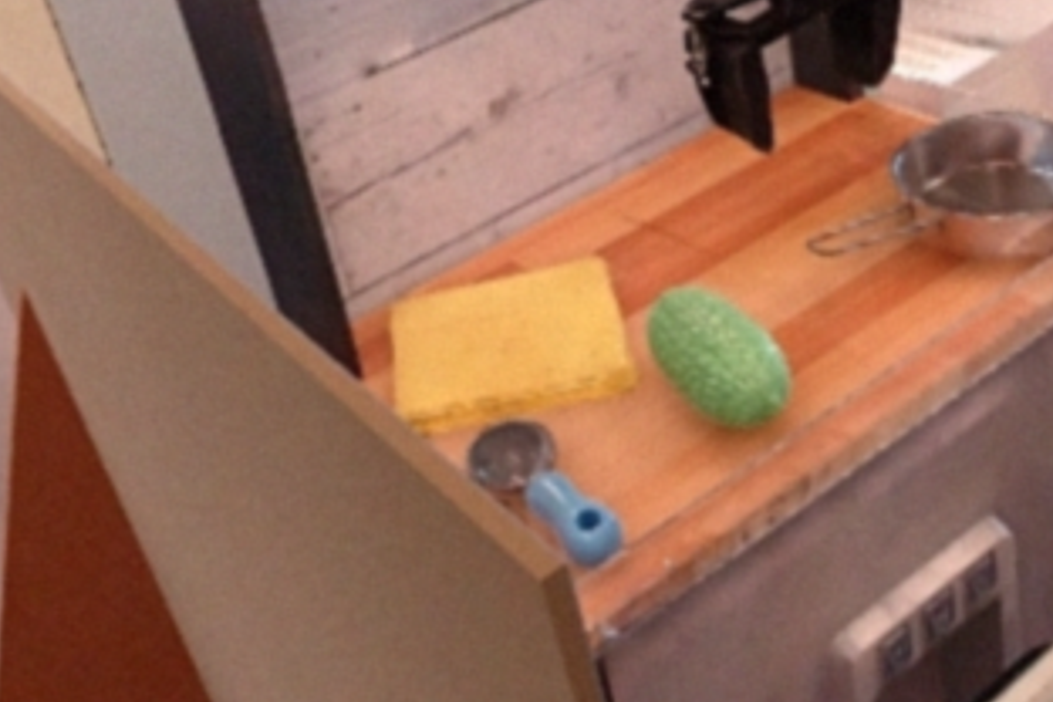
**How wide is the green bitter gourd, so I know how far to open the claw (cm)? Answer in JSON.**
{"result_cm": 4.2}

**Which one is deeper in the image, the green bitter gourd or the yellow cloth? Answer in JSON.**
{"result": "yellow cloth"}

